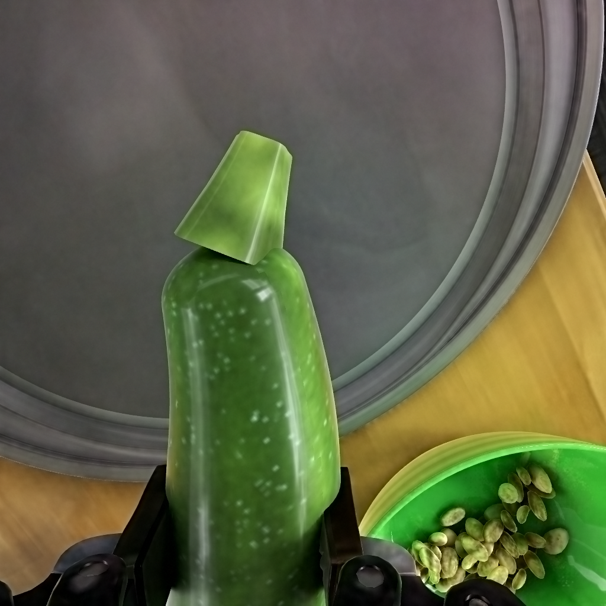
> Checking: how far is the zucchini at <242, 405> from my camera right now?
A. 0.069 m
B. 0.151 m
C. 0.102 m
C
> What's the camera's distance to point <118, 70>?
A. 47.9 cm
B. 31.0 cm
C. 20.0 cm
C
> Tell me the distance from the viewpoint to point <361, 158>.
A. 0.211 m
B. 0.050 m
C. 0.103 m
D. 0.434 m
A
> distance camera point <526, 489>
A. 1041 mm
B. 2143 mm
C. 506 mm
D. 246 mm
D
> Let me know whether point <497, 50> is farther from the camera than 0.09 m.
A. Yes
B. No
A
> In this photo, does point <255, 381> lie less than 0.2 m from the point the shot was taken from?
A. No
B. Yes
B
